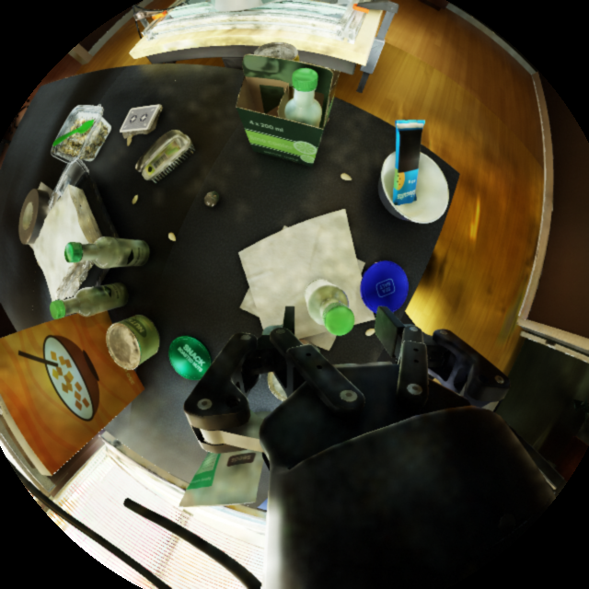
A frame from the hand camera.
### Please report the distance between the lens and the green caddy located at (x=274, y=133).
25.1 centimetres.

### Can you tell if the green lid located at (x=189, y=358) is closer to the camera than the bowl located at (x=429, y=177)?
No.

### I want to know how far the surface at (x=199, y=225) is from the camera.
33.9 centimetres.

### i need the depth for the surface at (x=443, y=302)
110.4 centimetres.

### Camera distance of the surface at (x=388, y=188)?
32.1 centimetres.

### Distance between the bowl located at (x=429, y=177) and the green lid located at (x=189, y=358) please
50.6 centimetres.

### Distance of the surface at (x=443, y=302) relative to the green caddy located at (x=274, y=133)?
124.4 centimetres.

